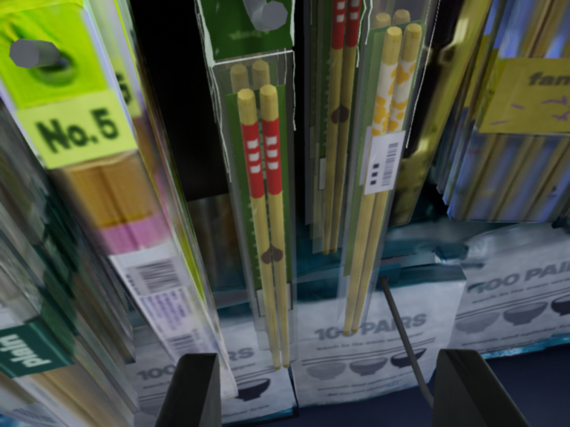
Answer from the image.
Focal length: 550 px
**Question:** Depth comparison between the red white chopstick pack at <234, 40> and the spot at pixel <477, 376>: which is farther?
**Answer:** red white chopstick pack at <234, 40>

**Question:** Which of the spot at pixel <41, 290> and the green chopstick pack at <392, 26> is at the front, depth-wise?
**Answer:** green chopstick pack at <392, 26>

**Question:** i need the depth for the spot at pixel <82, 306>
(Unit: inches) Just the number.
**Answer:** 10.4

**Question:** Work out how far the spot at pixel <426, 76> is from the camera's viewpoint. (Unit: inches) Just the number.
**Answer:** 11.2

